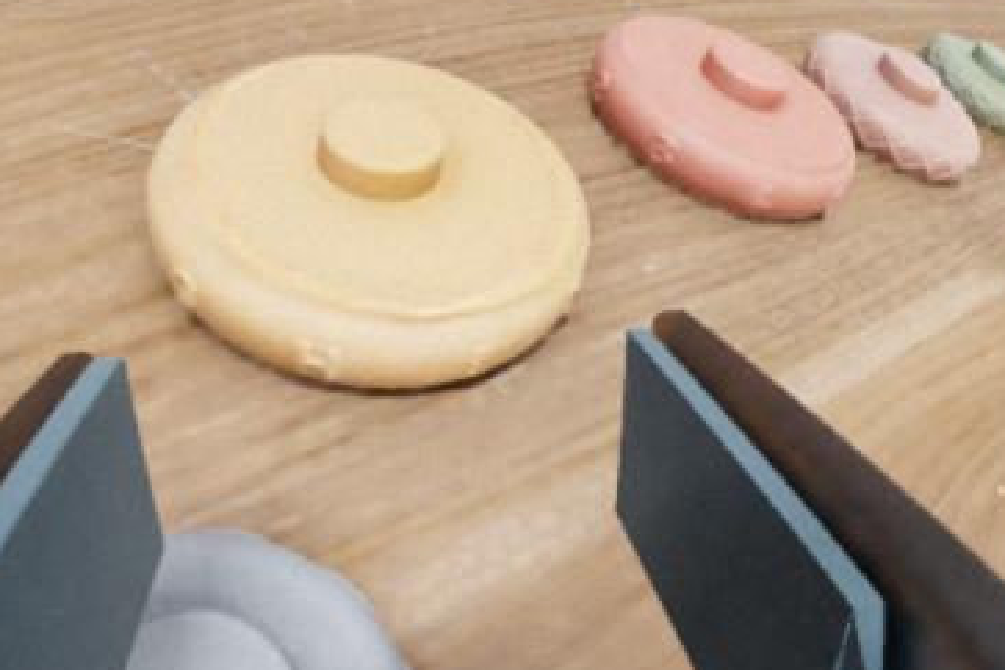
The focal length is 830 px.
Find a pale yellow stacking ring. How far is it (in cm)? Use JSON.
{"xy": [458, 197], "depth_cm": 16.0}
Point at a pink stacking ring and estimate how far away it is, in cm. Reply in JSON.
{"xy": [903, 103], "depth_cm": 24.1}
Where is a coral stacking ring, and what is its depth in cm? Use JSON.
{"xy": [798, 161], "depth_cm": 19.9}
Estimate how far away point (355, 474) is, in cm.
14.1
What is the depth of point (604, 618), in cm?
13.4
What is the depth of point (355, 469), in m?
0.14
